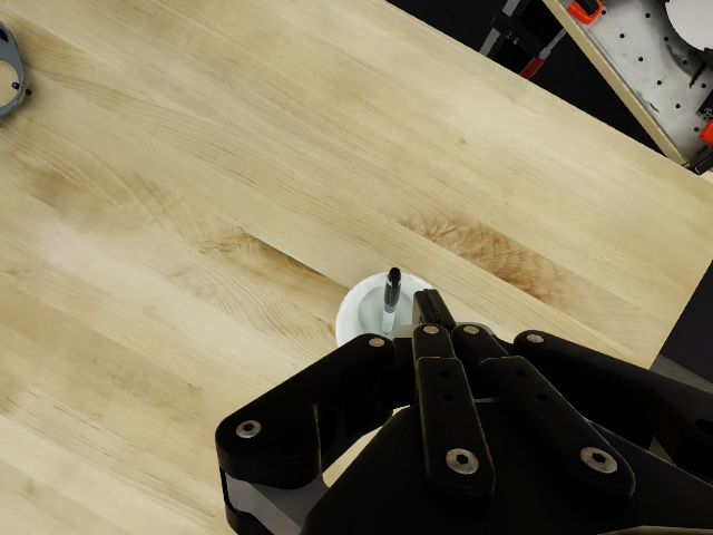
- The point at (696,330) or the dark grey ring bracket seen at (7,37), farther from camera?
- The point at (696,330)
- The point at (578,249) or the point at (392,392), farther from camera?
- The point at (578,249)
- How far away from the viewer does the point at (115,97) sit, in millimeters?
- 411 millimeters
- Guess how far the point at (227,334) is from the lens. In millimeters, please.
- 412 millimeters
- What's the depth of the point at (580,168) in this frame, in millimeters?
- 404 millimeters
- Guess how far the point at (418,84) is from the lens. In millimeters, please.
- 406 millimeters
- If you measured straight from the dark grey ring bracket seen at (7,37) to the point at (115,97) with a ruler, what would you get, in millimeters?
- 110 millimeters
